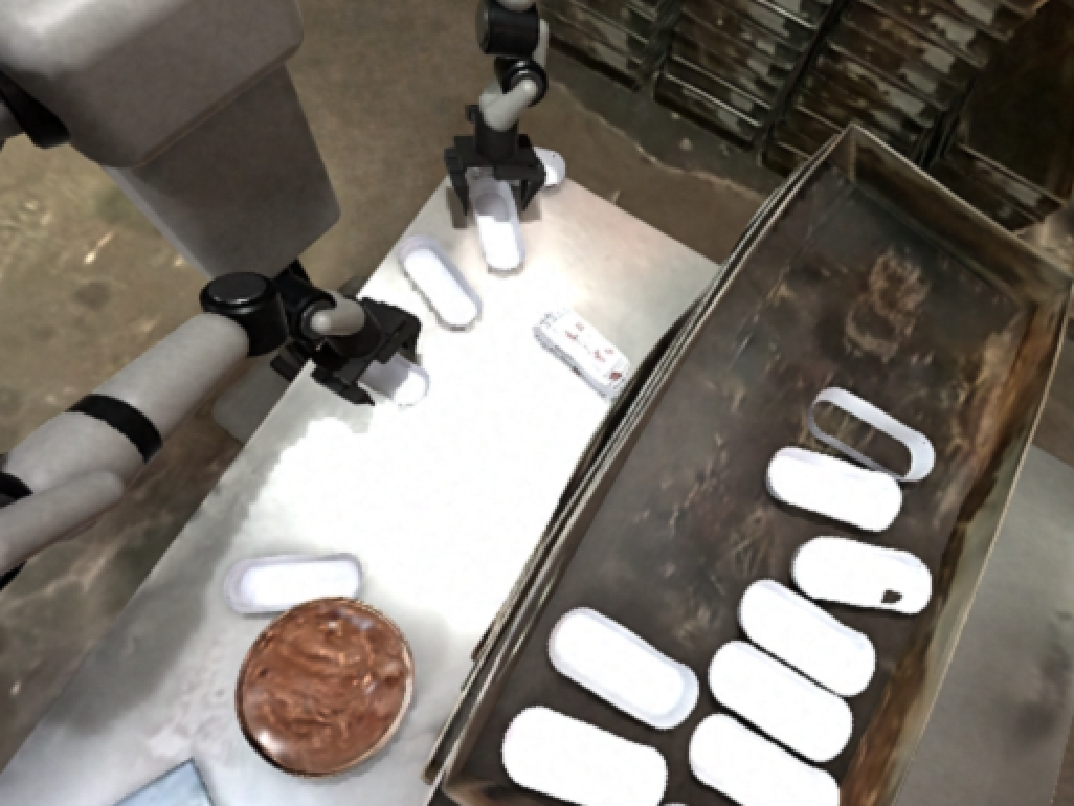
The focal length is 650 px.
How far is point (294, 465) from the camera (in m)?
0.829
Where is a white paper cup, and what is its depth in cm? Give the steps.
Location: (497, 197)
Endpoints: (487, 178), (507, 271)
Size in the image = √((507 - 487)² + (271 - 178)²) = 95 px
Actual size ≈ 14.7 cm
Depth = focal length · actual size / size in the image = 650 · 14.7 / 95 = 100.6 cm
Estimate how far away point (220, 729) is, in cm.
73.7
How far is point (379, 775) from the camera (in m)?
0.754
